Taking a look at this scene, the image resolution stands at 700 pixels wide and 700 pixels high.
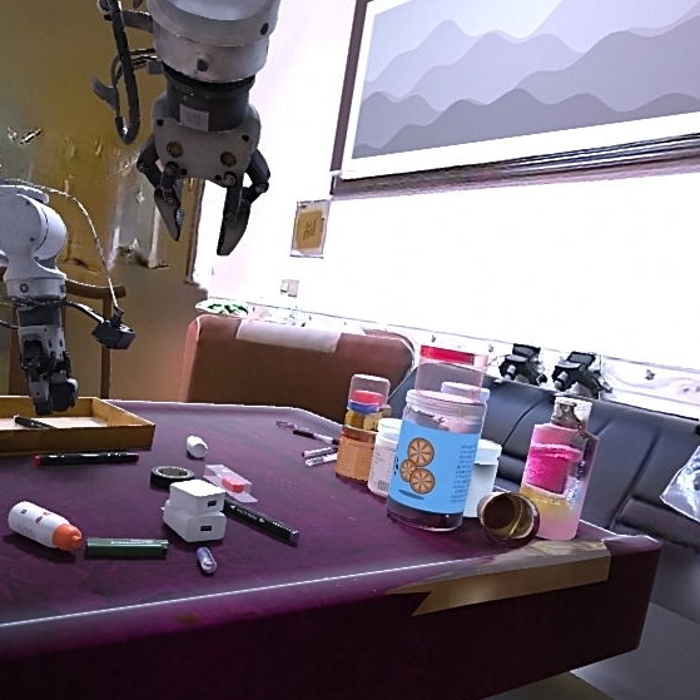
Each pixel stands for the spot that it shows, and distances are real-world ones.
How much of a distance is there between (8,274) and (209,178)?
0.502m

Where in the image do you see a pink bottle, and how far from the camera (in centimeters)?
[562,456], 89.9 centimeters

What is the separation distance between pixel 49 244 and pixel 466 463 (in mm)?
632

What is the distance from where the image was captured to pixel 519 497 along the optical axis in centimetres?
85.8

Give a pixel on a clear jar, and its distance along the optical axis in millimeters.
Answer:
(426, 476), 847 millimeters

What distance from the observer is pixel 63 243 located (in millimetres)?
929

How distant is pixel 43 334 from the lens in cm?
86.4

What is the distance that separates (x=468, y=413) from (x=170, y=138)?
515 millimetres

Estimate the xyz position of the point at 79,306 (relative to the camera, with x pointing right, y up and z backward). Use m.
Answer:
(-0.377, 0.057, -0.899)

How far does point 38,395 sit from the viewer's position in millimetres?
866

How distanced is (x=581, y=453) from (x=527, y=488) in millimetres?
86

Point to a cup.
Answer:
[510, 524]

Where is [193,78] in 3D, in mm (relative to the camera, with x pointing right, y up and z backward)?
(-102, 170, -438)

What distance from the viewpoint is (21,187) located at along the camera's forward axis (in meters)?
0.875

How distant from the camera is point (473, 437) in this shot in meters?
0.860

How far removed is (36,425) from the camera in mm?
986

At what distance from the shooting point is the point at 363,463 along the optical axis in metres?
1.028
